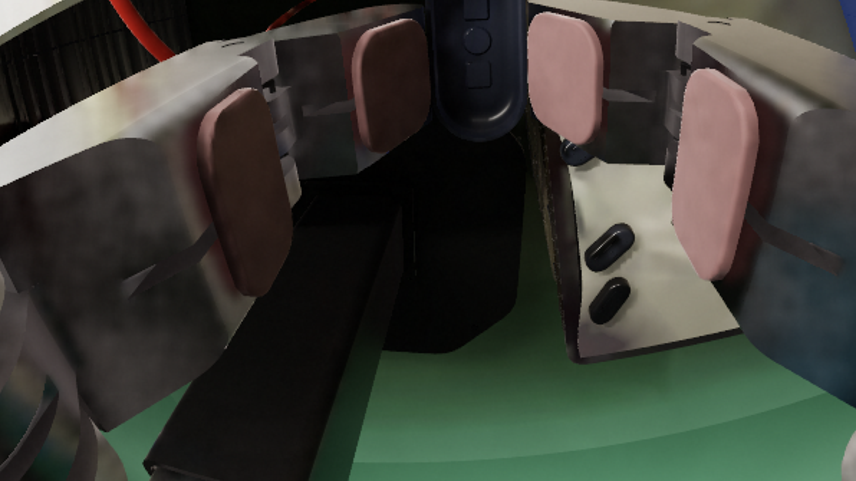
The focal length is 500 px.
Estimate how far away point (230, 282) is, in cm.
6.6
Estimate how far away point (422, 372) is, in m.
1.266
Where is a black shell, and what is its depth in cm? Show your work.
Position in the image: (625, 234)
Endpoints: (588, 268), (630, 226)
Size in the image = sqrt((630 - 588)^2 + (268 - 226)^2) = 59 px
Real size ≈ 5.7 cm
Distance = focal length * real size / size in the image = 500 * 5.7 / 59 = 48.3 cm
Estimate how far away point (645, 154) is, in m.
0.109
